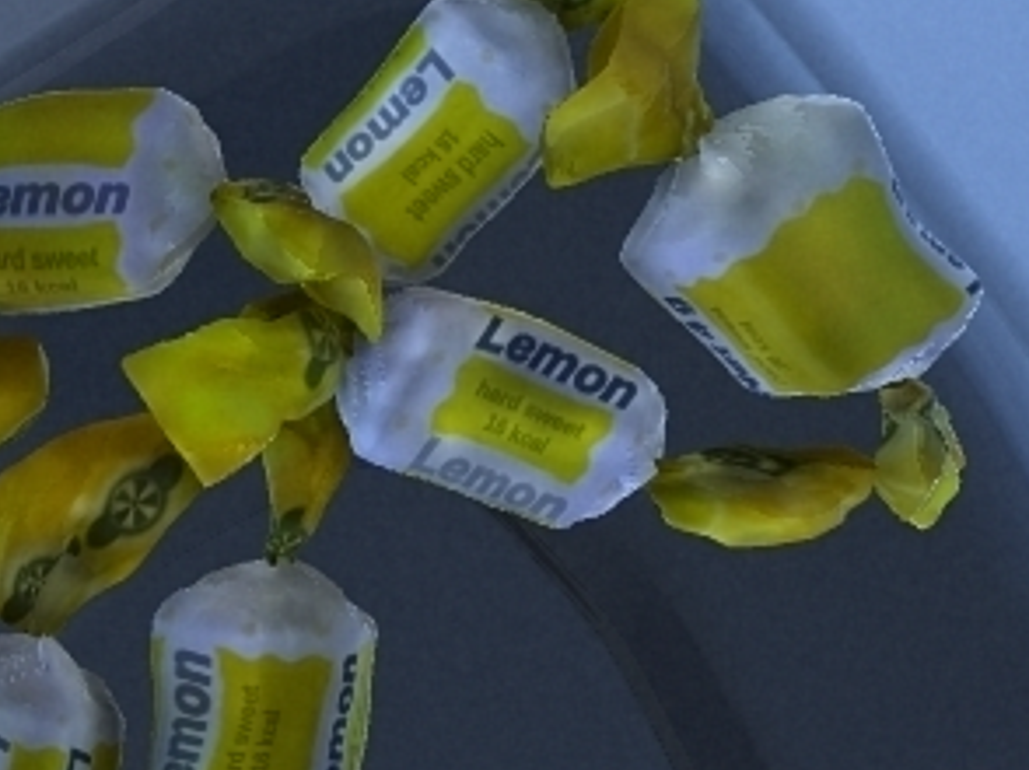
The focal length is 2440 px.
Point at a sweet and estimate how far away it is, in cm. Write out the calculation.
Location: (260, 677)
Edges: (154, 703), (370, 709)
Span in pixels = sqrt((370 - 154)**2 + (709 - 703)**2) = 216 px
True span ~ 1.7 cm
Distance = focal length * true span / span in pixels = 2440 * 1.7 / 216 = 19.2 cm
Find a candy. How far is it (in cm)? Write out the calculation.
Location: (789, 306)
Edges: (696, 337), (884, 149)
Span in pixels = sqrt((884 - 696)**2 + (337 - 149)**2) = 266 px
True span ~ 1.9 cm
Distance = focal length * true span / span in pixels = 2440 * 1.9 / 266 = 17.4 cm
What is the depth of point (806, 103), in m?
0.17
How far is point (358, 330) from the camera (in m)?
0.18
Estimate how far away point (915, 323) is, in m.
0.17
